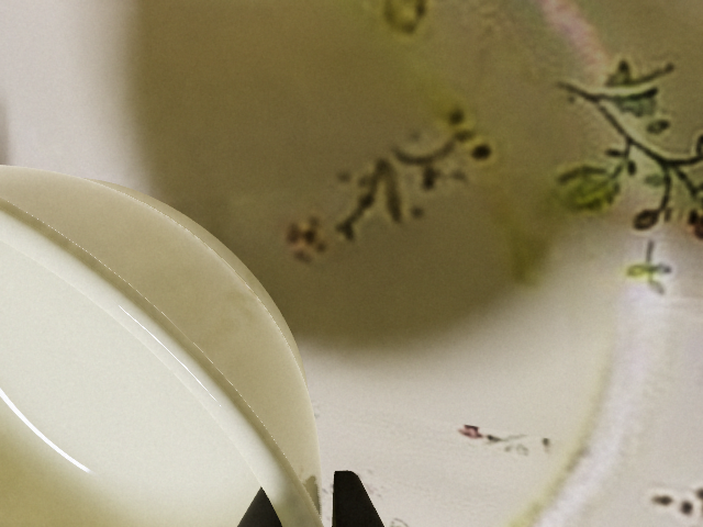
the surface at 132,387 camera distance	13.1 cm
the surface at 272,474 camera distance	7.5 cm
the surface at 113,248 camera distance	8.3 cm
